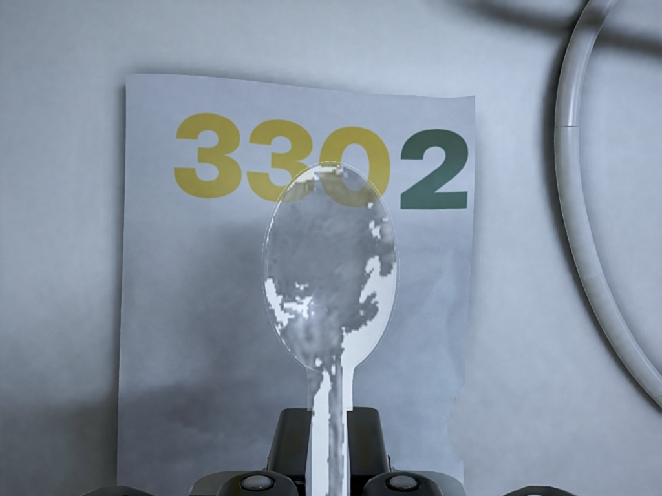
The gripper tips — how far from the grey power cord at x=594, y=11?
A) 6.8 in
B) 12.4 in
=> A) 6.8 in
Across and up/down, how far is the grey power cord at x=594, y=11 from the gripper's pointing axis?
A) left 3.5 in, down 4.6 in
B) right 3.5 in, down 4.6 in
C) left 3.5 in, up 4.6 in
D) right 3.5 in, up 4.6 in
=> D) right 3.5 in, up 4.6 in
